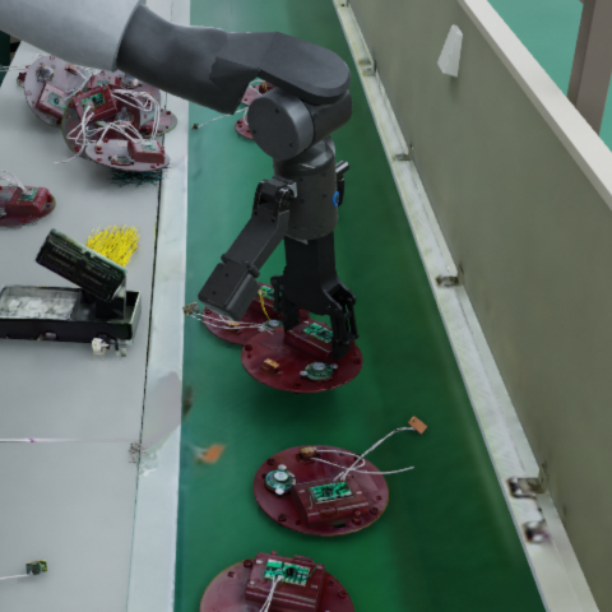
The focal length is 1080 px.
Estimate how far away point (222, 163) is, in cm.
165.3
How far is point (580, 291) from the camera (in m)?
0.924
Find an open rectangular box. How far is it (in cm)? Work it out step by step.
Location: (92, 273)
Opposite edges: (62, 341), (68, 236)
Apparent size = √((68 − 62)² + (341 − 236)²) = 105 px
Physical size ≈ 12.0 cm
Depth = focal length × physical size / apparent size = 1080 × 12.0 / 105 = 123.4 cm
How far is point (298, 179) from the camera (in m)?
0.967
